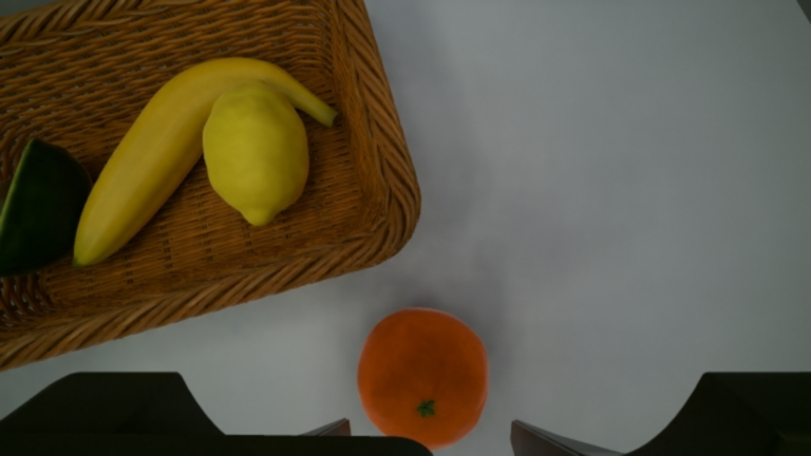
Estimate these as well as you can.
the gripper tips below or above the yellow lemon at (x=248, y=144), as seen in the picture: below
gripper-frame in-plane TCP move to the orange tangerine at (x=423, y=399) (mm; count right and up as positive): (-2, 3)
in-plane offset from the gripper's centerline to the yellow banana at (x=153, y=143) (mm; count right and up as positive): (-169, 113)
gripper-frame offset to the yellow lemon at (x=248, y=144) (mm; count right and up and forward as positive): (-94, 115, 64)
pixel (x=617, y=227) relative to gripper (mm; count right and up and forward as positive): (129, 57, 110)
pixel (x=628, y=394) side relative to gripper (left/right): right
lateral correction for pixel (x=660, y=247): right
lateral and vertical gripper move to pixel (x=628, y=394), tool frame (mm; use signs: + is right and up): (127, -36)
